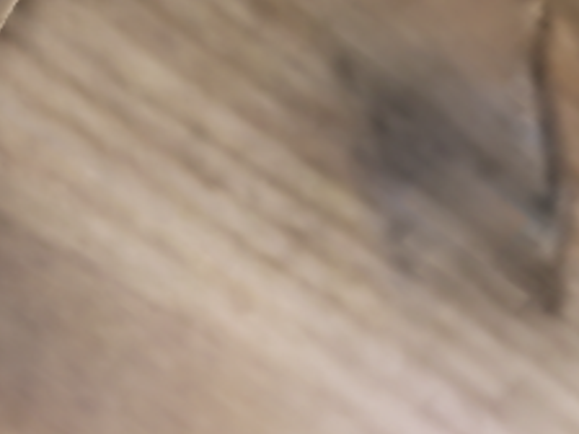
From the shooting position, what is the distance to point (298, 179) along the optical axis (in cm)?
21.0

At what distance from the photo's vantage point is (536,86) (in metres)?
0.201

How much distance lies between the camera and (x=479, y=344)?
8.59 inches

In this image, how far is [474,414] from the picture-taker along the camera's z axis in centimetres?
22.3

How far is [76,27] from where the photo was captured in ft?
0.669

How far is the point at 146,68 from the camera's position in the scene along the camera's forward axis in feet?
0.674

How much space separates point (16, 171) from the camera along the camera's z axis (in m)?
0.214

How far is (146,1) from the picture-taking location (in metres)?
0.201

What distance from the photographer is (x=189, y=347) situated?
22.3 cm
